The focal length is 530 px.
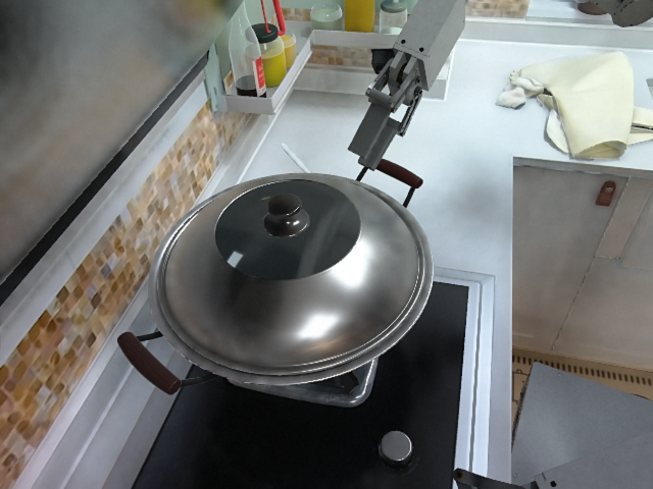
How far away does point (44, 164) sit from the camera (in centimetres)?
26.4

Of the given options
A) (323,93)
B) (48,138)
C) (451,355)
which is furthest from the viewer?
(323,93)

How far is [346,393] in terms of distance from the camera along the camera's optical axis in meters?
0.776

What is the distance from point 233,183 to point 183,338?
54.8cm

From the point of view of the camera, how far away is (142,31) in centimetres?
25.0

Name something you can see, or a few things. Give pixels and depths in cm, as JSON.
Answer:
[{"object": "cream cloth", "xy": [589, 85], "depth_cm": 128.8}, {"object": "pot lid", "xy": [314, 254], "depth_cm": 65.3}, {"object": "stove knob", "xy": [393, 446], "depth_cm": 69.5}, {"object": "sauce bottle", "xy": [238, 42], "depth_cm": 95.2}]

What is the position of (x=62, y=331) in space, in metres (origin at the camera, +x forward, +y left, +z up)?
(0.697, 0.348, -0.115)

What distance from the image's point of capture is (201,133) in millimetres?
1003

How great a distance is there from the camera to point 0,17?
0.109 m

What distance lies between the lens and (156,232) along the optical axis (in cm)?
89.4

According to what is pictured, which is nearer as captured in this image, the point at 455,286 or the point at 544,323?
the point at 455,286

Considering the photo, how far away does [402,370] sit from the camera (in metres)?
0.801

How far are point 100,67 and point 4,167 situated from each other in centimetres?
5.9

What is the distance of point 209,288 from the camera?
648 millimetres

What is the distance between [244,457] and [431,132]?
2.811 feet

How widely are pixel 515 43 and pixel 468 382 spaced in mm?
1178

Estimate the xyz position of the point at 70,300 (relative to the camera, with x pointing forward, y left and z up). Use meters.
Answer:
(0.704, 0.340, -0.074)

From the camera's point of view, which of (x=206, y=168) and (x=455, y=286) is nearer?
(x=455, y=286)
